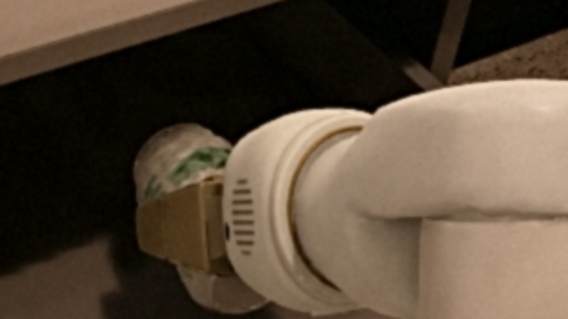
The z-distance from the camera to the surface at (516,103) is 0.469 m.
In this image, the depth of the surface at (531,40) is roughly 2.112 m.
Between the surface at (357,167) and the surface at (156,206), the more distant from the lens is the surface at (156,206).
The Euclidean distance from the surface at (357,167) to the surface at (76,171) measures 0.362 m.
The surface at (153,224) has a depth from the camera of 0.686 m.
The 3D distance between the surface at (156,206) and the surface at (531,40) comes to 1.517 m.
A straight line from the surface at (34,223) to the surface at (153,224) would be 0.150 m long.
